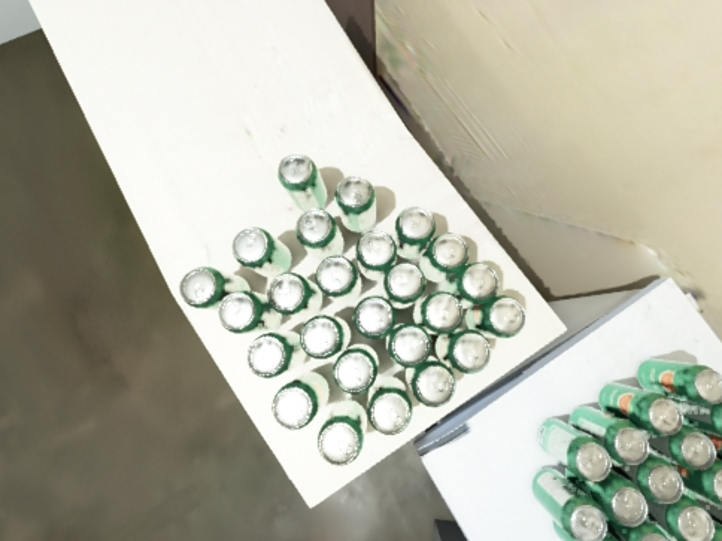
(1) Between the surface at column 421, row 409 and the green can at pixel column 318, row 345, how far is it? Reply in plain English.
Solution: Around 0.233 metres.
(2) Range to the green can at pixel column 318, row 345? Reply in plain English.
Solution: Roughly 0.463 metres.
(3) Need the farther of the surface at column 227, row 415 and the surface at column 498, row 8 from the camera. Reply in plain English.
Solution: The surface at column 227, row 415 is the more distant one.
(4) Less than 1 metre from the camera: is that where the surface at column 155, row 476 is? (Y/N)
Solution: N
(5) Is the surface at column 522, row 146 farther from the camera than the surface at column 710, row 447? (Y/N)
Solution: Y
